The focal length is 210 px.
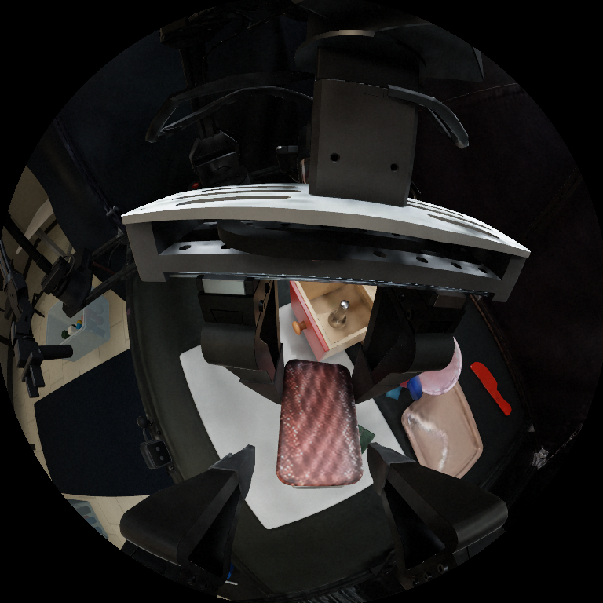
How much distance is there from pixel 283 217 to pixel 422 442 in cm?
42.6

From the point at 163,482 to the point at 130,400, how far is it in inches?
21.54

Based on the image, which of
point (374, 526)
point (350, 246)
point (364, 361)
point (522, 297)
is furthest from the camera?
point (522, 297)

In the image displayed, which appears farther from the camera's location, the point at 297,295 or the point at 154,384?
the point at 154,384

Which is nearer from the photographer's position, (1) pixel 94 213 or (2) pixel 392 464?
(2) pixel 392 464

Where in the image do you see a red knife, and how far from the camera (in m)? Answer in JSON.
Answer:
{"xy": [481, 371], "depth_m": 0.330}

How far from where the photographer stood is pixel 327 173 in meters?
0.047

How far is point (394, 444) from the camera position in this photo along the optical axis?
10.93 inches

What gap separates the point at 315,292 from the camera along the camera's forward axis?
359mm

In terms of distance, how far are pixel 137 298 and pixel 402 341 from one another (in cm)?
57.9

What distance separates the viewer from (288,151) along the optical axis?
115 mm

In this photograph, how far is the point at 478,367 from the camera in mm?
334

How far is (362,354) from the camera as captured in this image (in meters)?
0.116

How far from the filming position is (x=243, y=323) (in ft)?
0.228

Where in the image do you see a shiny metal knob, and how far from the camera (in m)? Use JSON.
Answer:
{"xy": [334, 320], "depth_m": 0.343}

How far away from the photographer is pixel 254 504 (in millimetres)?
229

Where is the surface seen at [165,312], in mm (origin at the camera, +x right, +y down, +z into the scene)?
(-283, 22, 378)

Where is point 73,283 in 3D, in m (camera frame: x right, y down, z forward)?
(-0.604, -0.047, 0.324)

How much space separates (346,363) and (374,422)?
0.113 metres
